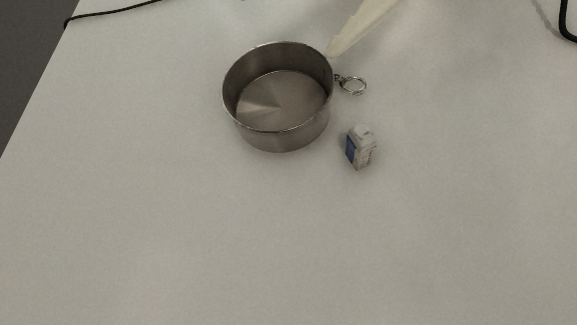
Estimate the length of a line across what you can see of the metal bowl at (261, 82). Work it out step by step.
Actual size ≈ 8.3 cm
Edges: (246, 51), (324, 130)
Apparent size = √((324 - 246)² + (130 - 51)²) = 111 px
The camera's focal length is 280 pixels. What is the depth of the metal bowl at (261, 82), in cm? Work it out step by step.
Depth = focal length × actual size / apparent size = 280 × 8.3 / 111 = 20.9 cm
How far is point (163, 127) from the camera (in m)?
0.227
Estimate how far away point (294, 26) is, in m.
0.258
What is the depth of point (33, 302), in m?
0.179
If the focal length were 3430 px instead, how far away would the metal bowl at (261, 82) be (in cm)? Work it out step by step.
Depth = focal length × actual size / apparent size = 3430 × 8.3 / 111 = 256.5 cm
